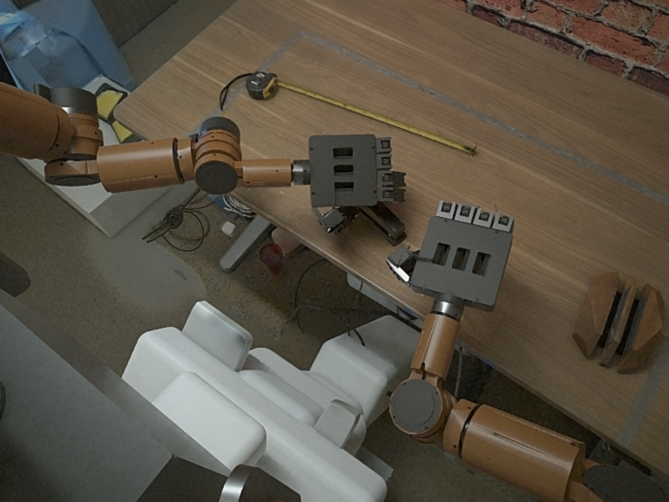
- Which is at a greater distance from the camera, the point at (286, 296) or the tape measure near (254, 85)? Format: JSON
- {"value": "point at (286, 296)"}
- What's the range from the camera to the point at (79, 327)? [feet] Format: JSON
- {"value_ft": 6.6}
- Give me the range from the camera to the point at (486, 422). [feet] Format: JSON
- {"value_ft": 2.4}
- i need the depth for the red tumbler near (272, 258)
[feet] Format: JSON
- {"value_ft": 6.6}
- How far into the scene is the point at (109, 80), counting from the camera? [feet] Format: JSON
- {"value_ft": 7.6}
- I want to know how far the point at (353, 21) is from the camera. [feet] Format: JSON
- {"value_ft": 4.6}
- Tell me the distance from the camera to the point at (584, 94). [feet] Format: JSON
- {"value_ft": 4.0}
